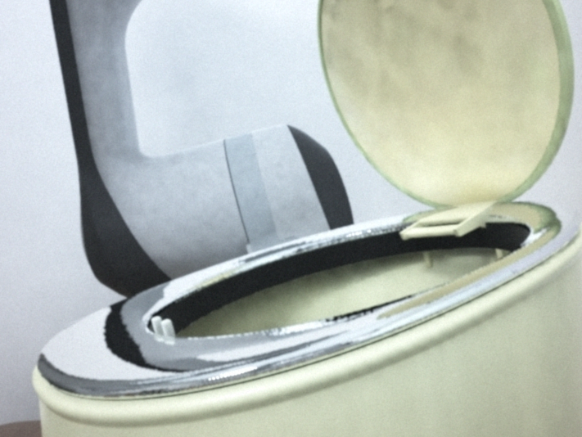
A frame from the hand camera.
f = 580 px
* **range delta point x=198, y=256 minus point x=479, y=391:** 287 mm.
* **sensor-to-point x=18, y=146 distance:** 585 mm.
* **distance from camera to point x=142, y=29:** 604 mm.
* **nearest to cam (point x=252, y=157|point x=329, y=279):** Point x=329, y=279.
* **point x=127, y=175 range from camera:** 375 mm.
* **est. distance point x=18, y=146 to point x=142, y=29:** 173 mm.
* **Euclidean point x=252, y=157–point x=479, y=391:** 299 mm.
